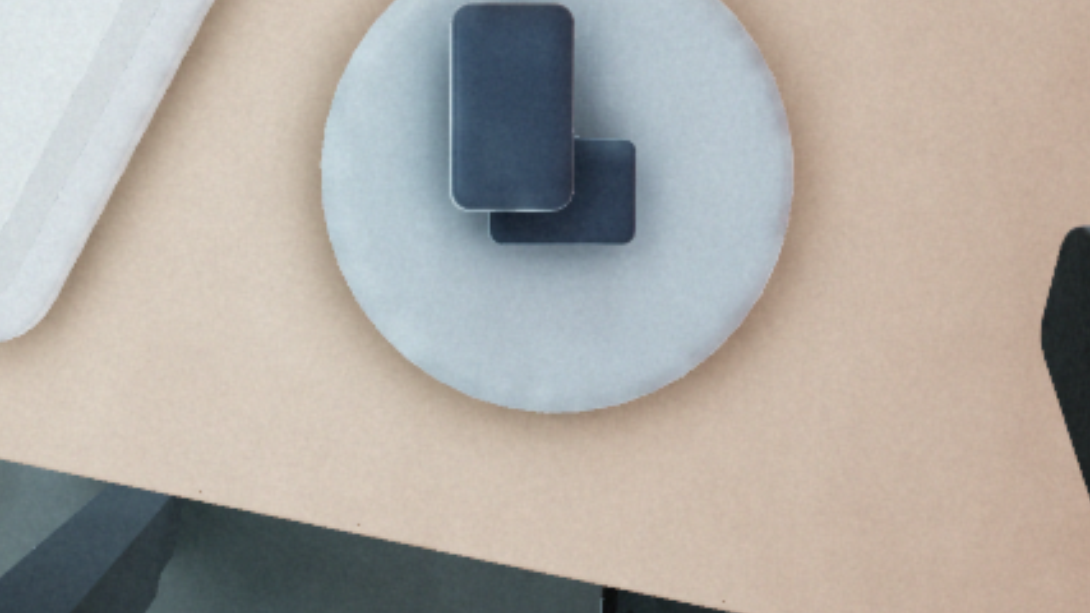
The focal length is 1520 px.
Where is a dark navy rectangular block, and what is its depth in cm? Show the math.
Location: (509, 149)
Edges: (542, 2), (542, 245)
Size in the image = 245 − 2 = 243 px
Real size ≈ 3.5 cm
Distance = focal length × real size ÷ size in the image = 1520 × 3.5 ÷ 243 = 21.9 cm
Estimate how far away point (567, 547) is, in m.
0.249
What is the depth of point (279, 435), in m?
0.245
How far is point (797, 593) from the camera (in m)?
0.252
